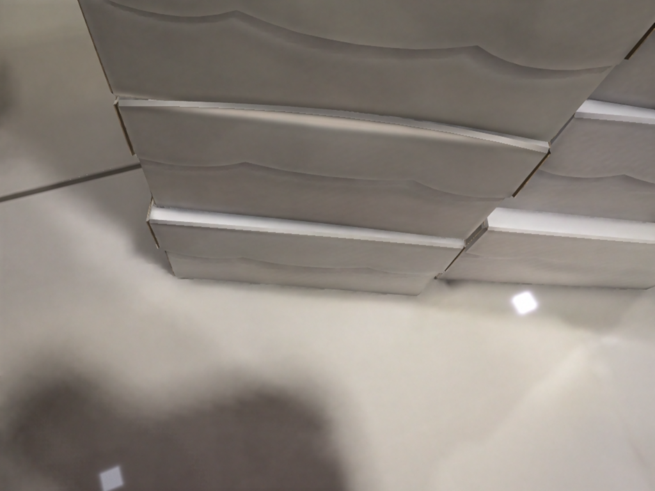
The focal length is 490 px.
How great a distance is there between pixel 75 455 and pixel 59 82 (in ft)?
0.77

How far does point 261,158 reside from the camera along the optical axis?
0.17m

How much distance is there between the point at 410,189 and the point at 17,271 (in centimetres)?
21.5

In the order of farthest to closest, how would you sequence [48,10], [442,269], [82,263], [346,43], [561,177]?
[48,10]
[82,263]
[442,269]
[561,177]
[346,43]

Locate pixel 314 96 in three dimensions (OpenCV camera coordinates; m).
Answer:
(-0.004, -0.044, 0.143)

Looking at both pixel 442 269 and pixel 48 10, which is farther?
pixel 48 10

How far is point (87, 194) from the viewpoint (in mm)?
287

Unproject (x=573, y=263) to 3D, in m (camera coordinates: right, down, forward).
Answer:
(0.134, 0.010, 0.265)

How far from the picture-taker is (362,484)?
0.774ft

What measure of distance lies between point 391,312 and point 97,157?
0.664ft

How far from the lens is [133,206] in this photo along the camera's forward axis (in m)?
0.29

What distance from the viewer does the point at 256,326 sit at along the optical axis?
10.41 inches

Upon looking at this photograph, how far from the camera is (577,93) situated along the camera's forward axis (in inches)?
5.44

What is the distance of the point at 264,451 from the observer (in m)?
0.24

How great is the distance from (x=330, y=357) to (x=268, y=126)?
0.15m

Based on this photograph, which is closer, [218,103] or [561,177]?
[218,103]

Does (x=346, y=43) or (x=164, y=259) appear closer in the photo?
(x=346, y=43)

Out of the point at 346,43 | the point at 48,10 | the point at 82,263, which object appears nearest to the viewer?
the point at 346,43

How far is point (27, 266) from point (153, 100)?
16.8 centimetres

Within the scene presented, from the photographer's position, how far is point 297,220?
0.699 ft

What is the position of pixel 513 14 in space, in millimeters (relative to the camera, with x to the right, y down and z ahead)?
(44, -54, 114)

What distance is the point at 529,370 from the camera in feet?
0.90

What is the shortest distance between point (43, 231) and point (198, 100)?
0.583 ft
